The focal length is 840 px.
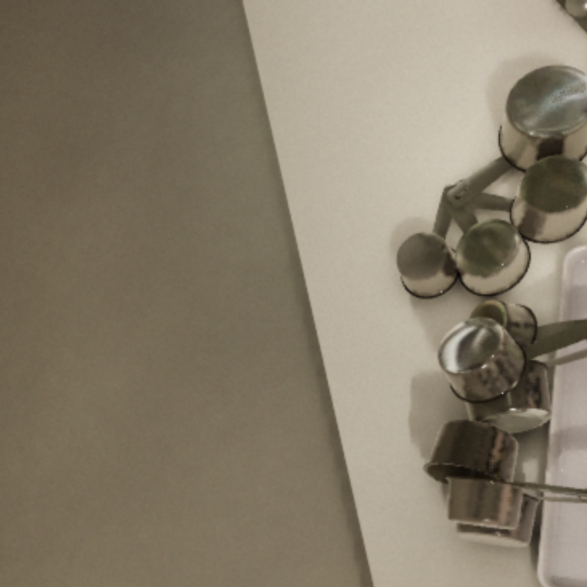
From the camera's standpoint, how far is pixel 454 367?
2.223ft

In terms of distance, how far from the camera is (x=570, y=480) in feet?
2.28

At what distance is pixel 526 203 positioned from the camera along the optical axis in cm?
78.4

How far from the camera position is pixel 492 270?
77.0cm

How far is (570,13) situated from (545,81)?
130mm

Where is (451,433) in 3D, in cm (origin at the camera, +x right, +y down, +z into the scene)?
(13.0, 11.6, 68.7)

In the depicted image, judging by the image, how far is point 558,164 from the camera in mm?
789

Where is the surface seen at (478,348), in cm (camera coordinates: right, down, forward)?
(14.8, 4.6, 67.8)

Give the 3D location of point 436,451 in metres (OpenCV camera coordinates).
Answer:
(0.119, 0.132, 0.690)

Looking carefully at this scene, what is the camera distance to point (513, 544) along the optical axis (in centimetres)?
66.3

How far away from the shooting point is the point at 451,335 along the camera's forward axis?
0.70 m

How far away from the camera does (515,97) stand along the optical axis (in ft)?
2.72

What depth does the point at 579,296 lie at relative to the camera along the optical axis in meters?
0.77
